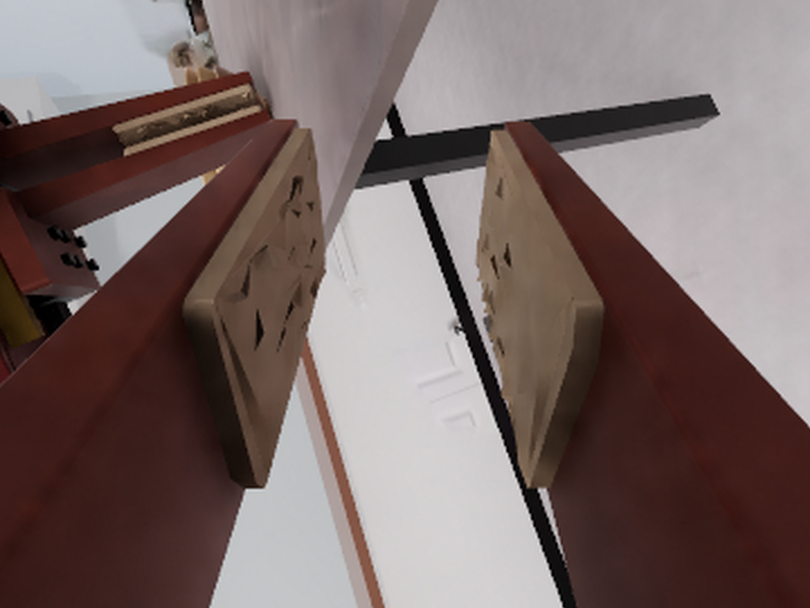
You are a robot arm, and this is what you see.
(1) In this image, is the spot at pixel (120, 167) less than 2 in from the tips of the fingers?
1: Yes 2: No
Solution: 2: No
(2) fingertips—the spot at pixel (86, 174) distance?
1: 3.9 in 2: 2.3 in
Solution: 1: 3.9 in
